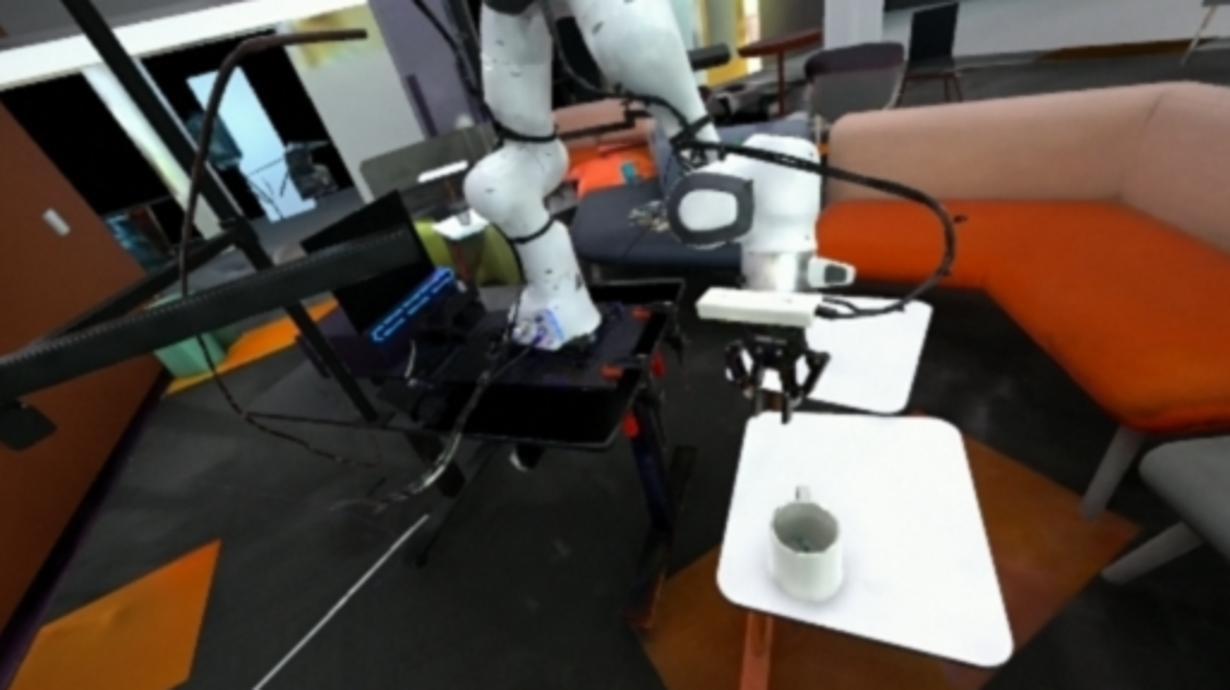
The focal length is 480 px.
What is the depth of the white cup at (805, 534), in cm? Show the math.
Real size ≈ 15.1 cm
Edge pixels: (805, 486), (805, 600)
Size in pixels = 600 - 486 = 114 px
Depth = focal length · real size / size in pixels = 480 · 15.1 / 114 = 63.6 cm
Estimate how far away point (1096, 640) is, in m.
1.068
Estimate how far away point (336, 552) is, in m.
1.765
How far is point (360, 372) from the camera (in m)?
1.192
